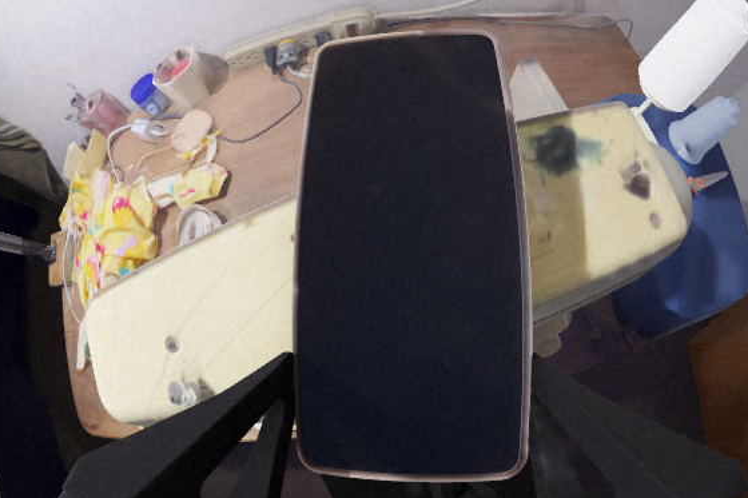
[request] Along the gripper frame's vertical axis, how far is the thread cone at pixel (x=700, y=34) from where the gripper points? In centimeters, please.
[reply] up 14.9
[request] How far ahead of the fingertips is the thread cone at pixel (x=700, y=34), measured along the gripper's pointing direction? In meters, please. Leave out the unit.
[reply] 0.091
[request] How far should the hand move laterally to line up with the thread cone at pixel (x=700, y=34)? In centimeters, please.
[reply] right 17.9
